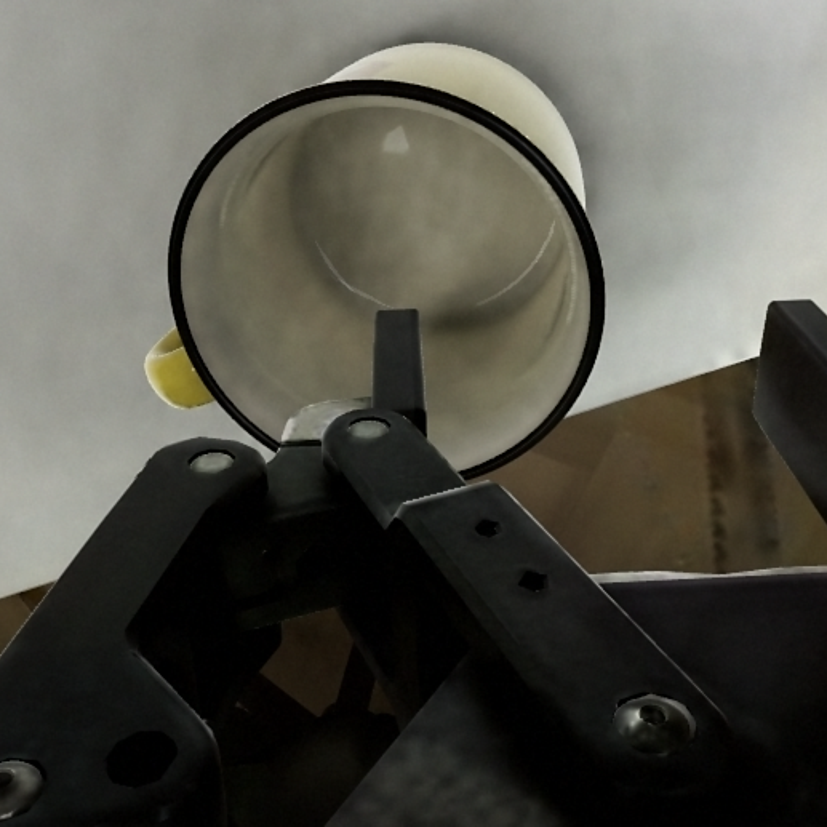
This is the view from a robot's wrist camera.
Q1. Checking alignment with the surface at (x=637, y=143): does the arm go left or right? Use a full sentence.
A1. The lateral correction needed for the surface at (x=637, y=143) is to the right.

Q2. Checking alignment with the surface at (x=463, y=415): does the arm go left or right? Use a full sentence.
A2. The lateral correction needed for the surface at (x=463, y=415) is to the left.

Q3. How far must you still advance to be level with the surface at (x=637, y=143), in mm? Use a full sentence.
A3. The approach depth from the fingertips to the surface at (x=637, y=143) is about 126 millimetres.

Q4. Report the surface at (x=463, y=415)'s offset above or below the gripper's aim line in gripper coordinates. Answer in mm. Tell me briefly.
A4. Move the gripper 49 millimetres down.

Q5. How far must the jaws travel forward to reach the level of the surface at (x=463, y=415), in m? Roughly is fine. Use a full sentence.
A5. The fingertips would draw even with the surface at (x=463, y=415) after a forward move of 0.07 metres.

